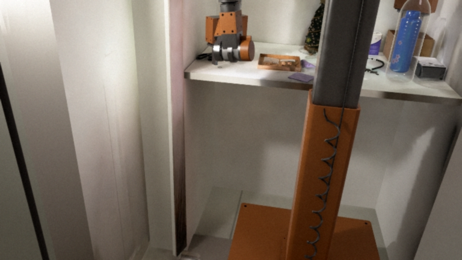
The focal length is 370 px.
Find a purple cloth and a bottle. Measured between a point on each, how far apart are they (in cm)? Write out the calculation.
Purple cloth: at (302, 76), depth: about 132.0 cm
Bottle: at (404, 62), depth: about 125.3 cm
Difference across the image: about 33.5 cm
Depth difference = 132.0 - 125.3 = 6.7 cm
Straight-line distance = sqrt(difference across the image^2 + depth difference^2) = sqrt(33.5^2 + 6.7^2) = 34.2 cm
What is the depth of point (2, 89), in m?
0.828
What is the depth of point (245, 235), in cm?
146.3
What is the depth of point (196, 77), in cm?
132.6
